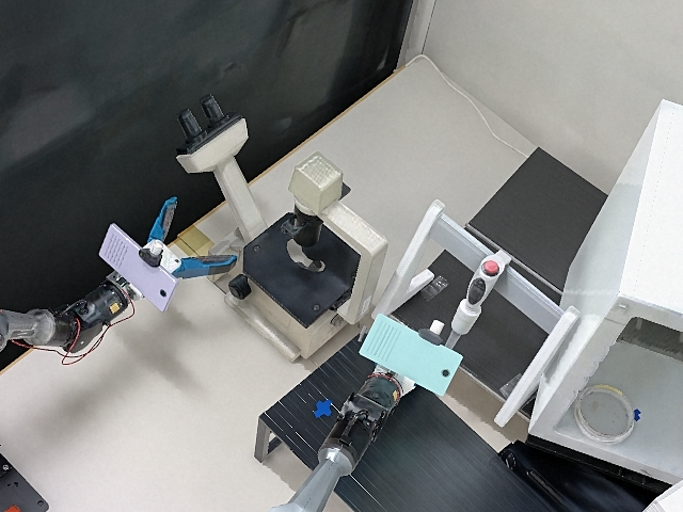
Distance, the beige microscope @ x=287, y=302 to the petri dish lid @ x=607, y=419? I need it in meters. No need to be exact. Digits only. 0.6
Pick the nearer of the spot at pixel x=419, y=53 and the petri dish lid @ x=607, y=419. petri dish lid @ x=607, y=419
Range to the spot at pixel x=263, y=239? I need it in meters. No need to be exact. Digits only. 2.1
Please tell me the depth of the beige microscope @ x=287, y=302 as seen from the camera. I need it in meters. No need to be exact. Digits only. 2.1
Please report the distance between the lens and the spot at pixel x=539, y=264. I need it in meters. No need to be exact. Digits only. 2.2
